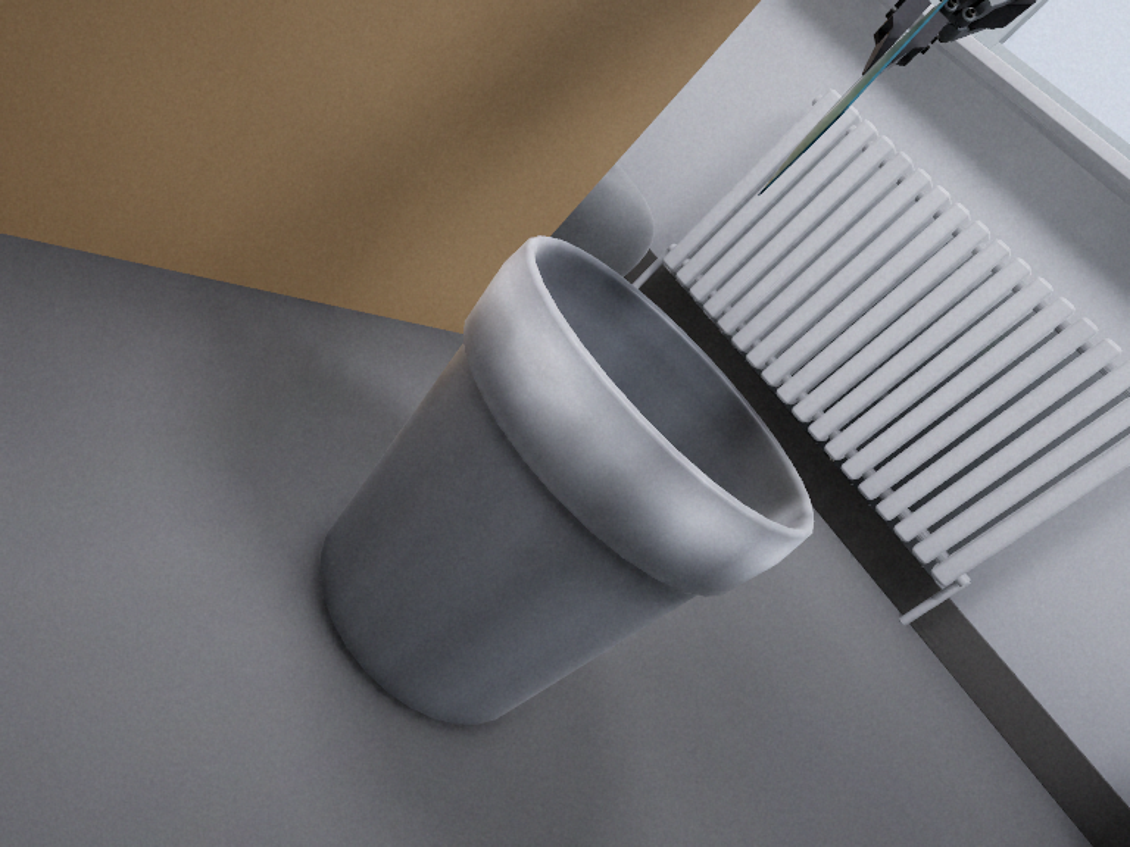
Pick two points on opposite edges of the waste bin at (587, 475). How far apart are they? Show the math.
Real size ≈ 37.5 cm
Edges: (375, 680), (704, 351)
Size in the image = √((704 - 375)² + (680 - 351)²) = 465 px
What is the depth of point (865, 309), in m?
1.778
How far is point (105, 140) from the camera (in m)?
0.564
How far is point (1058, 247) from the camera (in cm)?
163.1
